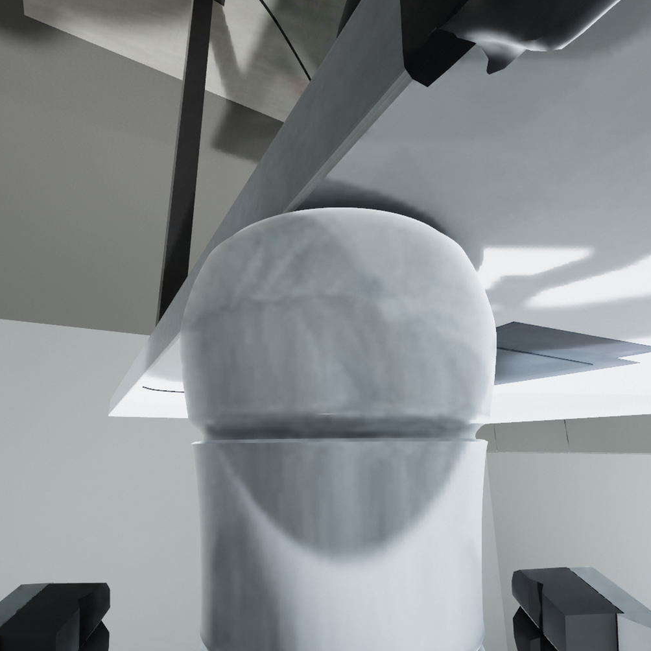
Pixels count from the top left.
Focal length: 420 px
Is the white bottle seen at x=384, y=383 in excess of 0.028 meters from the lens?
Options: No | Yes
Yes
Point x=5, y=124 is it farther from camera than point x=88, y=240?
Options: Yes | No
No
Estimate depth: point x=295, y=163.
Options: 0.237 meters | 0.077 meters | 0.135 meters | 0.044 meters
0.077 meters
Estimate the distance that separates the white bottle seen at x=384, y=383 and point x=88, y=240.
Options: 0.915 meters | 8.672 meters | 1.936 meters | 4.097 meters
1.936 meters
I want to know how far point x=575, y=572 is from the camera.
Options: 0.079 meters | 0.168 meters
0.079 meters
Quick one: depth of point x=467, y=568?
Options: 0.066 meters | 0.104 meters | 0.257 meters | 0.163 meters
0.066 meters
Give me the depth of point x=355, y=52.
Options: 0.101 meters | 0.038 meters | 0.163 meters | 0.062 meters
0.062 meters
